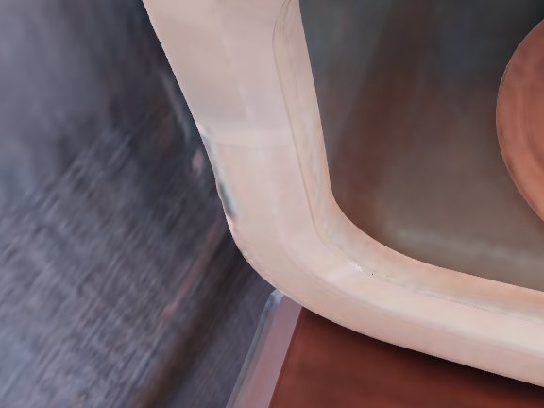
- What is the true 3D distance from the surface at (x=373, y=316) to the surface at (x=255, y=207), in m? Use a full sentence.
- The distance separating the surface at (x=373, y=316) and the surface at (x=255, y=207) is roughly 0.044 m.
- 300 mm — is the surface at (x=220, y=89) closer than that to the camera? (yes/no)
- Yes.
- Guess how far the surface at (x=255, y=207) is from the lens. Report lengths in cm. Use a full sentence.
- From the lens, the surface at (x=255, y=207) is about 16.3 cm away.
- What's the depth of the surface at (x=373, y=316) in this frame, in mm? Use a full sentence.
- In camera coordinates, the surface at (x=373, y=316) has a depth of 188 mm.
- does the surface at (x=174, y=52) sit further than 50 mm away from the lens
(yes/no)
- Yes.
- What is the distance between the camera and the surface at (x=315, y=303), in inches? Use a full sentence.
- The estimated depth of the surface at (x=315, y=303) from the camera is 7.6 in.
